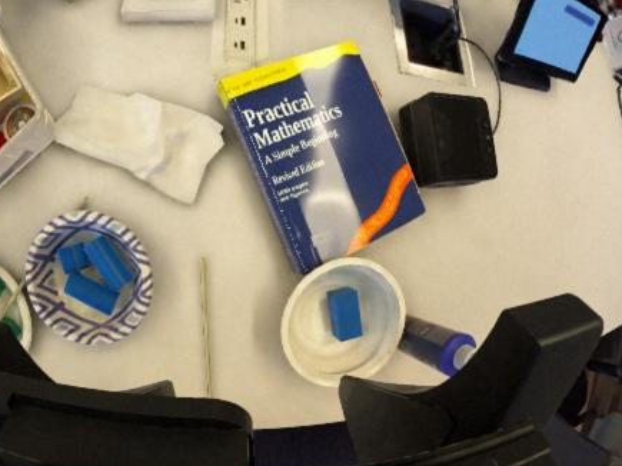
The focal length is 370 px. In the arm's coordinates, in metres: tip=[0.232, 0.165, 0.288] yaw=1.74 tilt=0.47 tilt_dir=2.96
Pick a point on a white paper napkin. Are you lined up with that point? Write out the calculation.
White paper napkin: at (158, 137)
Going straight down, the gripper lands at: (212, 286)
Error right in the image ~ -0.060 m
Error up in the image ~ 0.171 m
Image right, in the arm's axes = (cos(yaw), sin(yaw)) = (cos(1.74), sin(1.74)) = (-0.168, 0.986)
Image up, in the arm's axes = (-sin(yaw), cos(yaw)) = (-0.986, -0.168)
Move = error right * image right + error up * image up = -0.060 * (-0.168, 0.986) + 0.171 * (-0.986, -0.168) = (-0.159, -0.088) m
Goal = tip + move = (0.232, 0.165) + (-0.159, -0.088) = (0.073, 0.077) m
Distance to move = sqrt((-0.159)**2 + (-0.088)**2) = 0.182 m
Lined up (within 0.02 m)? 0.182 >= 0.02, so no
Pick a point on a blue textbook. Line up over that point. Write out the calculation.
Blue textbook: at (319, 100)
Going straight down, the gripper lands at: (212, 286)
Error right in the image ~ 0.125 m
Error up in the image ~ 0.214 m
Image right, in the arm's axes = (cos(yaw), sin(yaw)) = (cos(1.74), sin(1.74)) = (-0.168, 0.986)
Image up, in the arm's axes = (-sin(yaw), cos(yaw)) = (-0.986, -0.168)
Move = error right * image right + error up * image up = 0.125 * (-0.168, 0.986) + 0.214 * (-0.986, -0.168) = (-0.232, 0.087) m
Goal = tip + move = (0.232, 0.165) + (-0.232, 0.087) = (0.000, 0.252) m
Distance to move = sqrt((-0.232)**2 + 0.087**2) = 0.248 m
Already lined up (within 0.02 m)? 0.248 >= 0.02, so no
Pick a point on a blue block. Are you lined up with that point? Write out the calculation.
Blue block: at (342, 300)
Going straight down, the gripper lands at: (212, 286)
Error right in the image ~ 0.148 m
Error up in the image ~ -0.022 m
Image right, in the arm's axes = (cos(yaw), sin(yaw)) = (cos(1.74), sin(1.74)) = (-0.168, 0.986)
Image up, in the arm's axes = (-sin(yaw), cos(yaw)) = (-0.986, -0.168)
Move = error right * image right + error up * image up = 0.148 * (-0.168, 0.986) + (-0.022) * (-0.986, -0.168) = (-0.003, 0.150) m
Goal = tip + move = (0.232, 0.165) + (-0.003, 0.150) = (0.229, 0.315) m
Distance to move = sqrt((-0.003)**2 + 0.150**2) = 0.150 m
Lined up (within 0.02 m)? 0.150 >= 0.02, so no
